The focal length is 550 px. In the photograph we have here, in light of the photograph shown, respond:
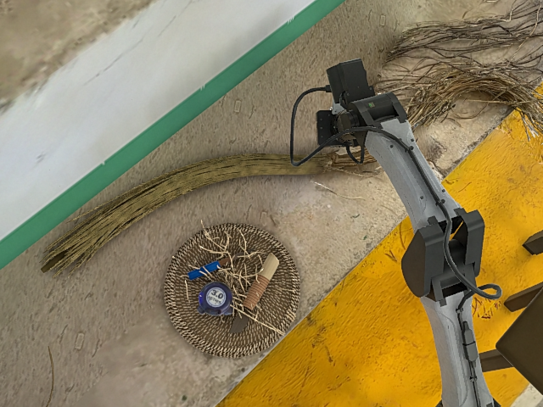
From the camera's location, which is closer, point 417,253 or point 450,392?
point 417,253

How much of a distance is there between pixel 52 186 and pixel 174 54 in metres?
0.286

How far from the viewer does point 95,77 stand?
0.742 meters

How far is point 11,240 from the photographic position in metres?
0.920

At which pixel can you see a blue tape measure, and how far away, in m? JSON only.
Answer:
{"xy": [221, 302], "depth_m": 0.947}

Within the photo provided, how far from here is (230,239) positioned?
3.354ft

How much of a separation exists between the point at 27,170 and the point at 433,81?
2.663ft

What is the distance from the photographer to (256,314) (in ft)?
3.190

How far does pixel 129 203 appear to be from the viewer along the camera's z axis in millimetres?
1016

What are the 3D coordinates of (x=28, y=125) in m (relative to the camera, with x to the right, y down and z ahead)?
(-0.313, -0.100, 0.713)

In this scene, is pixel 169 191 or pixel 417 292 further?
pixel 169 191

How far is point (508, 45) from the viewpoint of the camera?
48.10 inches

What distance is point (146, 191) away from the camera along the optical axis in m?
1.031

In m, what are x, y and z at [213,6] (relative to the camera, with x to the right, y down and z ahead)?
(-0.087, -0.295, 0.828)

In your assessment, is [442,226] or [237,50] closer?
[442,226]

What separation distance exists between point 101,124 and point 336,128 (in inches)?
15.53

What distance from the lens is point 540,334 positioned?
1.088m

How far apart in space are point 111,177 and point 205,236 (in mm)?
207
